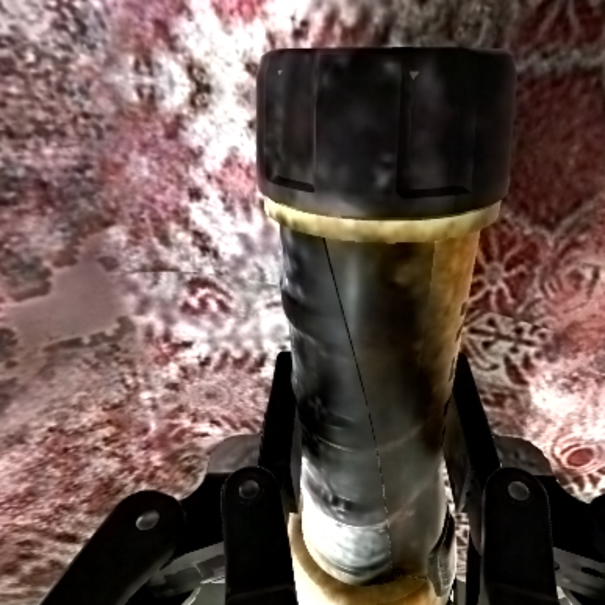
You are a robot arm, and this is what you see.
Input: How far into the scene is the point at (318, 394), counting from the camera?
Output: Looks like 10.3 cm.
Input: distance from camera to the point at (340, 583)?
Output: It's 13.1 cm away.
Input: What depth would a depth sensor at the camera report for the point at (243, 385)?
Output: 18.9 cm from the camera.
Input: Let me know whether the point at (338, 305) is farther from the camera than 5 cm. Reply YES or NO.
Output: YES
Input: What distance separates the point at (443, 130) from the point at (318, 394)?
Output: Approximately 6.2 cm.
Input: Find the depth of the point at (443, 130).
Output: 6.8 cm.
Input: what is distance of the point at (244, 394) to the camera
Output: The camera is 19.3 cm from the point at (244, 394).
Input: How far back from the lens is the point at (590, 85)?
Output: It's roughly 11.8 cm from the lens.
